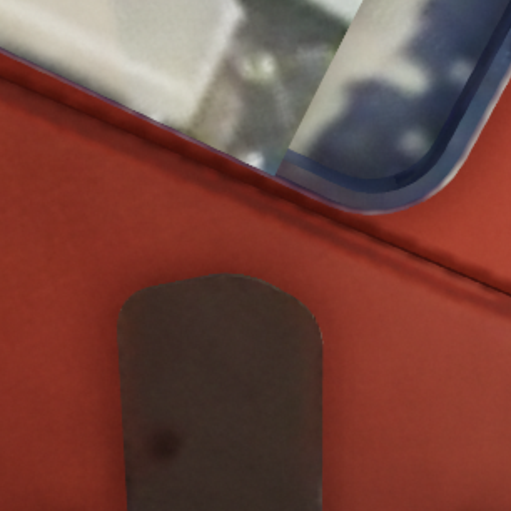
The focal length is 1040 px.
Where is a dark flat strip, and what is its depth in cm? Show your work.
Position in the image: (222, 409)
Opposite edges: (125, 465), (322, 465)
Size in the image = 322 - 125 = 197 px
Real size ≈ 1.9 cm
Distance from the camera = focal length · real size / size in the image = 1040 · 1.9 / 197 = 10.0 cm
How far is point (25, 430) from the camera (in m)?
0.10
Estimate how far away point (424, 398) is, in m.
0.10
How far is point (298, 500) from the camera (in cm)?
10.4
